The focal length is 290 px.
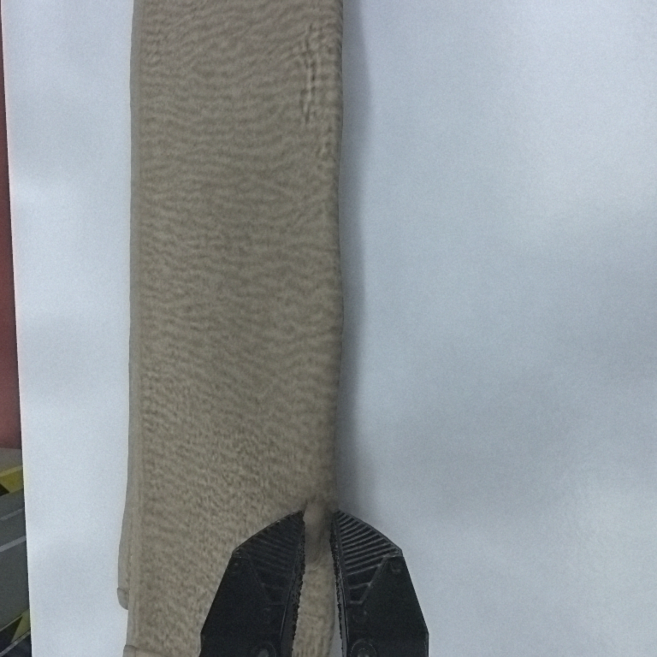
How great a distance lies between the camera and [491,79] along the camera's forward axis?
0.141 metres

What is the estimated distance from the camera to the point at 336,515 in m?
0.153

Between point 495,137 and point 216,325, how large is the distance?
182mm

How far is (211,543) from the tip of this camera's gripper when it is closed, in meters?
0.079

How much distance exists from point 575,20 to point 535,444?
0.190 meters

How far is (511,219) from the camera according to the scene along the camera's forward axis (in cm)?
13.8

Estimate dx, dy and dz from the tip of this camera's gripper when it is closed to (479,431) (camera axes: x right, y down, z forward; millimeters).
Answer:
(78, -57, -21)

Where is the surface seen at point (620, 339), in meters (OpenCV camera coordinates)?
(0.123, 0.005, 0.124)

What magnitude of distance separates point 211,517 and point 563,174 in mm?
268

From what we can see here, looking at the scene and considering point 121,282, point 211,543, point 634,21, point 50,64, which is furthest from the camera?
point 50,64

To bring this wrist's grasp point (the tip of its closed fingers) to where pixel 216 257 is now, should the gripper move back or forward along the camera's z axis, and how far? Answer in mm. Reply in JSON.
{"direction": "forward", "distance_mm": 24}

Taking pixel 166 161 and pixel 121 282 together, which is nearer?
pixel 166 161

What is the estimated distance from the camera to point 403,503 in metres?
0.154

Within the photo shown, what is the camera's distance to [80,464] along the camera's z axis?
247mm

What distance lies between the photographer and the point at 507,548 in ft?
0.452

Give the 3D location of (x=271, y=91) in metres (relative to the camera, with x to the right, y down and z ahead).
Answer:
(-0.033, -0.135, 0.168)

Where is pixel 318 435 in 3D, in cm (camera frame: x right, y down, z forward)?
(-0.5, 5.7, 15.4)

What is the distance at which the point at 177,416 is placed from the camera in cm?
19.7

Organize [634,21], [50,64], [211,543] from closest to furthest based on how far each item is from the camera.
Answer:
[634,21]
[211,543]
[50,64]

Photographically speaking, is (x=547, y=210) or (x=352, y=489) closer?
(x=547, y=210)

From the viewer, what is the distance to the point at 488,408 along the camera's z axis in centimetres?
14.1

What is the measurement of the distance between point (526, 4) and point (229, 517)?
312 mm

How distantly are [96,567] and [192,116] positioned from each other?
35.4 centimetres

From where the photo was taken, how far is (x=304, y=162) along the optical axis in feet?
0.520

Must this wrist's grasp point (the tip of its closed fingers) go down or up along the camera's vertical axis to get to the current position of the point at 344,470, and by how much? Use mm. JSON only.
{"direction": "up", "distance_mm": 26}

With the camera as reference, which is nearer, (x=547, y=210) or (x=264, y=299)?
(x=547, y=210)

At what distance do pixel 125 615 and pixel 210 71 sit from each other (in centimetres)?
39.9
